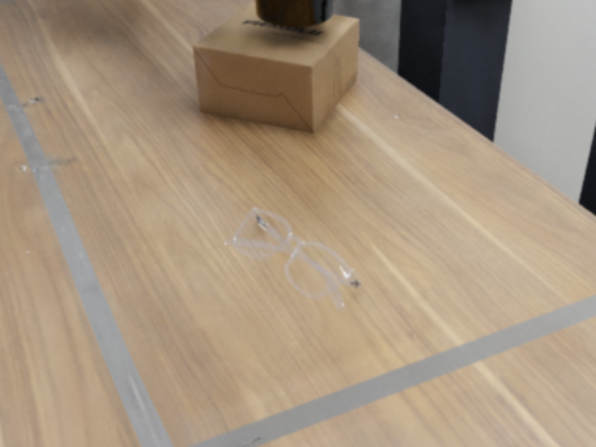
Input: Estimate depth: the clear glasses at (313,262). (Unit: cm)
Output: 64
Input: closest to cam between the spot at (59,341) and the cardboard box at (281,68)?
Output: spot at (59,341)
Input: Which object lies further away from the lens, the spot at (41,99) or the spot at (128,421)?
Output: spot at (41,99)
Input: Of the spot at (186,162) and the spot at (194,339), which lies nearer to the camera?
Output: spot at (194,339)
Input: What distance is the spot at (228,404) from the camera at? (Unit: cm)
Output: 55
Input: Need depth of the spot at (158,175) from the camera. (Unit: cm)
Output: 81
